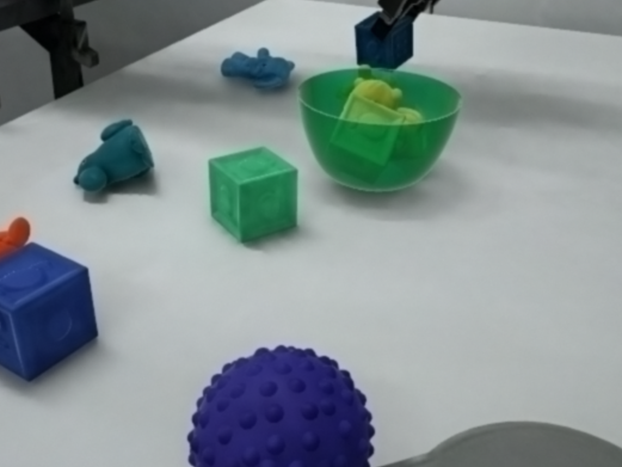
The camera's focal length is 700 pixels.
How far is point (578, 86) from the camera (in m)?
0.941
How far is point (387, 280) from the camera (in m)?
0.521
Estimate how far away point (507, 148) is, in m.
0.747
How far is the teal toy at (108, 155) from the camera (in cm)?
64.2
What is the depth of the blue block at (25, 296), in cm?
43.8
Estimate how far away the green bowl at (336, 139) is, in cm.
61.6
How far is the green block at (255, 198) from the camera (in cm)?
59.0
